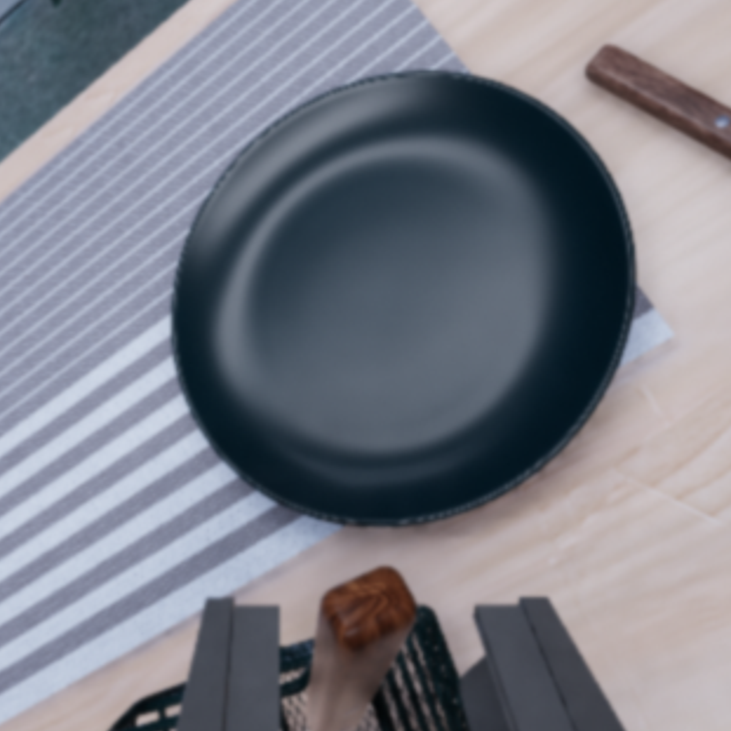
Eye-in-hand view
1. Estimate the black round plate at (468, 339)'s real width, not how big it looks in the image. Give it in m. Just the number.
0.211
